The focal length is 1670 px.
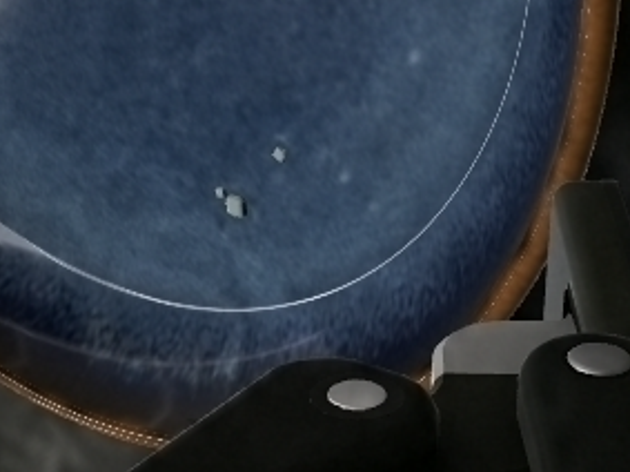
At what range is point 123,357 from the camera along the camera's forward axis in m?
0.326

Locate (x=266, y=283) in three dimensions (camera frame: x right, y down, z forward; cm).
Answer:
(-0.9, 0.9, 30.6)

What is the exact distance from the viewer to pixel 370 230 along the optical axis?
28.5 cm

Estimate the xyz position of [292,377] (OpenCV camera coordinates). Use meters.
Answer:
(-0.002, 0.010, 0.122)

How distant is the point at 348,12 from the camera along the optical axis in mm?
269

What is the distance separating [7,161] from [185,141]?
0.166 ft

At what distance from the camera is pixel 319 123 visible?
283 mm

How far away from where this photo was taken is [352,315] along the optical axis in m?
0.291

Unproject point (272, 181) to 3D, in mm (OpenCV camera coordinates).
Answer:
(-7, -10, 295)

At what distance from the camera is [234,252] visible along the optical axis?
30.8cm

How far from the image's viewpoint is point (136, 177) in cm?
31.6

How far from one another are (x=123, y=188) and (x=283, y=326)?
43mm

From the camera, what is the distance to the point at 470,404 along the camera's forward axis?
0.423 feet

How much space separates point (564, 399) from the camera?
0.118 m
